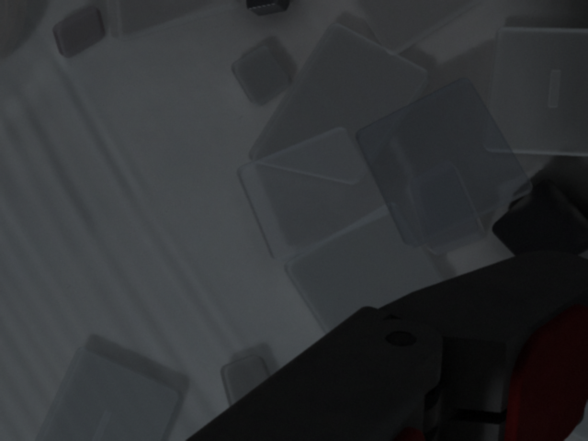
Q: Determine whether the spot at pixel (481, 7) is located at a distance greater than 0.2 m from the camera. Answer yes or no.
A: yes
Q: Determine whether the translucent square at (443, 141) is located at a distance greater than 0.3 m from the camera. Answer yes or no.
A: yes
Q: Determine whether the spot at pixel (464, 23) is located at a distance greater than 0.9 m from the camera. Answer yes or no.
A: no
Q: Determine whether the spot at pixel (246, 271) is located at a distance greater than 0.25 m from the camera. Answer yes or no.
A: yes
Q: Determine whether the spot at pixel (482, 410) is located at a distance greater than 0.26 m from the camera. Answer yes or no.
A: yes
